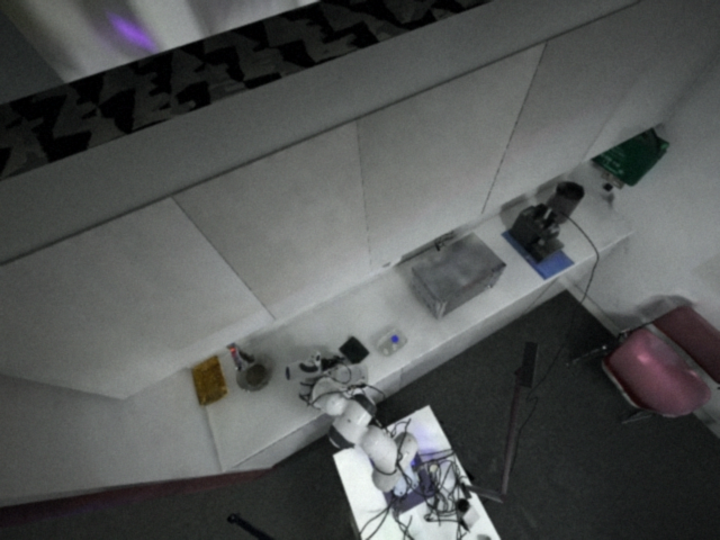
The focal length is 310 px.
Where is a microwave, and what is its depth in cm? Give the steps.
Pixel: (447, 291)
Opposite edges: (418, 296), (493, 252)
Apparent size = √((493 - 418)² + (296 - 252)²) = 87 px
Physical size ≈ 49.9 cm
Distance from the camera = focal length × physical size / apparent size = 310 × 49.9 / 87 = 177.8 cm
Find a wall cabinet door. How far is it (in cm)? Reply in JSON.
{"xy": [288, 222], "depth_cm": 89.7}
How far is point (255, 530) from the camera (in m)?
1.117
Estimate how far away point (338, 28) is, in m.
0.845
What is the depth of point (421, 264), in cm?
180.7
